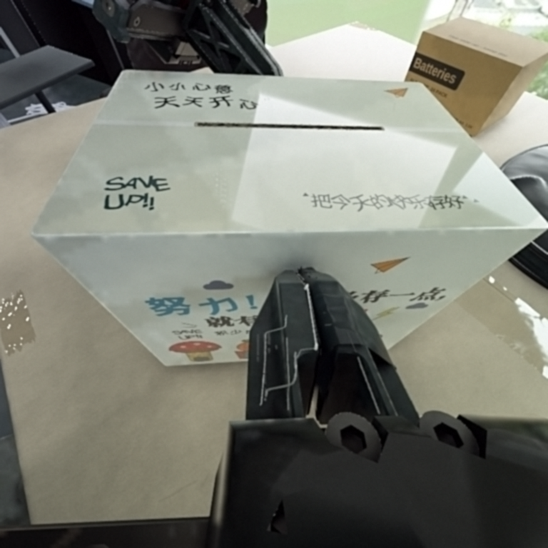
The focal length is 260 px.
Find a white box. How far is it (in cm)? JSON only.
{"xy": [162, 232], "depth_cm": 8.1}
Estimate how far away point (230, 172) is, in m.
0.099
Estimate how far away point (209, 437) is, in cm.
18.6
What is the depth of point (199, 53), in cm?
15.9
